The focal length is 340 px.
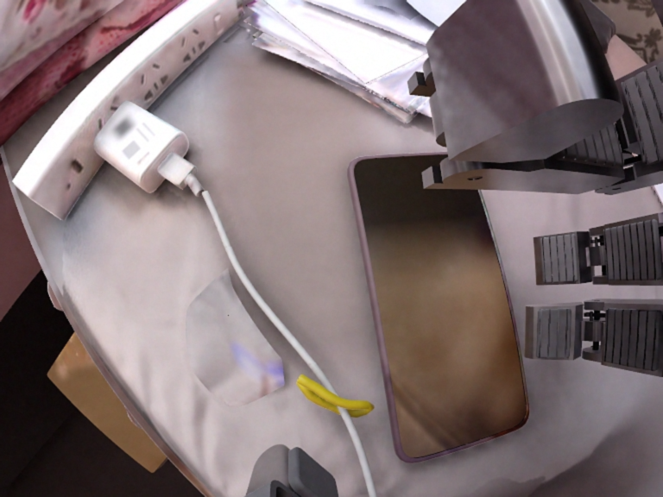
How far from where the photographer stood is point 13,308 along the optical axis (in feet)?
1.095

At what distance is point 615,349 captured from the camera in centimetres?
9.1

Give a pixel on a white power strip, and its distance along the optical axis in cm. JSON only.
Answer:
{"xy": [59, 162], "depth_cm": 15.5}

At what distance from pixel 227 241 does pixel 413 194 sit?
10.3cm

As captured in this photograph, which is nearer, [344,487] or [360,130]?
[344,487]

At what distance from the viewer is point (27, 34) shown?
14.2 centimetres

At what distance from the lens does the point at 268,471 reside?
8.0 centimetres

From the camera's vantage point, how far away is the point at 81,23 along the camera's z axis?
0.581 ft

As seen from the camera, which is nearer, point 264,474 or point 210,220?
point 264,474

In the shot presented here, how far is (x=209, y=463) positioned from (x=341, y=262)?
5.08 inches

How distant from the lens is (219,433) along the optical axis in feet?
0.493

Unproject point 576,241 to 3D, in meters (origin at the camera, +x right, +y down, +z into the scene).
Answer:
(0.106, -0.003, 0.122)

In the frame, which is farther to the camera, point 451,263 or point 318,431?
point 451,263

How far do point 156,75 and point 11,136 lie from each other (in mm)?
167

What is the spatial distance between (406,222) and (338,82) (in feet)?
0.379

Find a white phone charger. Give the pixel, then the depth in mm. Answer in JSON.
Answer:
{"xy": [148, 138], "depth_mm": 176}

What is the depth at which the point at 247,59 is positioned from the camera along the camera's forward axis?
0.228m

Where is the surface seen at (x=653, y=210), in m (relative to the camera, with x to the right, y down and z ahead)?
(0.292, -0.034, 0.212)

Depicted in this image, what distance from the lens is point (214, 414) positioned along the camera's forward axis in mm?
153
